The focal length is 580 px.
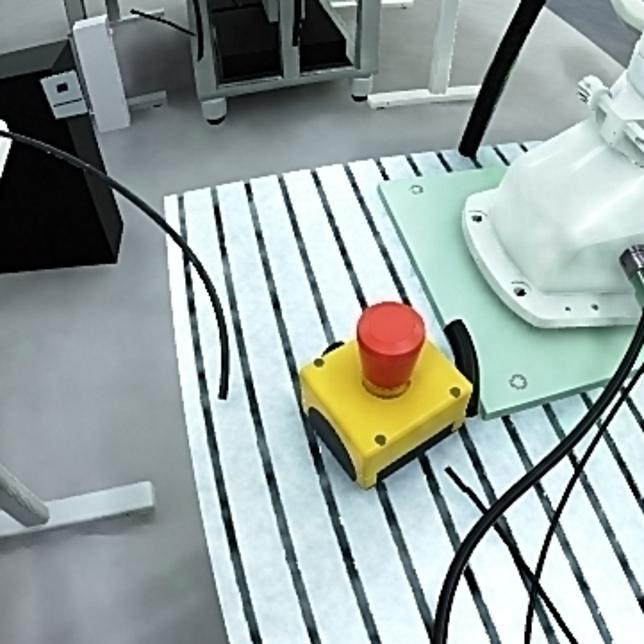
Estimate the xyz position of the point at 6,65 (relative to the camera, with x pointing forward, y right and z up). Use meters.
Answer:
(1.102, -0.732, 0.576)

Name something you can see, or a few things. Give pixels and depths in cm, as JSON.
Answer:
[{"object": "emergency stop button", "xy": [380, 421], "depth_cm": 30.1}]

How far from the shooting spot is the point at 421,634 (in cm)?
27.7

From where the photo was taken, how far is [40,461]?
45.55 inches

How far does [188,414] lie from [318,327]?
11.0 centimetres

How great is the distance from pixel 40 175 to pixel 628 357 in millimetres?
1346

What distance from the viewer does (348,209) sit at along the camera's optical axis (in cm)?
48.9

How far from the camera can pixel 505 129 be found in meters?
1.882

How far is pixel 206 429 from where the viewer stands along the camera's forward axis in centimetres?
36.4

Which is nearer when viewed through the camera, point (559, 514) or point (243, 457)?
point (559, 514)

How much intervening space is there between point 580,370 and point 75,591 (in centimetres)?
102.8

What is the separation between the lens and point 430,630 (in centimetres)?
28.0

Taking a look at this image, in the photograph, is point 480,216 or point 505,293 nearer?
point 505,293

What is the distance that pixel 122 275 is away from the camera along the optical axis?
1.488 m

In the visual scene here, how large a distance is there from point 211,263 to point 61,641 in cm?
89.8

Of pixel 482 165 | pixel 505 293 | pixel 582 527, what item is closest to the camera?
pixel 582 527

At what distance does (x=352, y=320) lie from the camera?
413 millimetres

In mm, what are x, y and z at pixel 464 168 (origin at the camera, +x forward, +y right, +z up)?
(524, 133, 146)
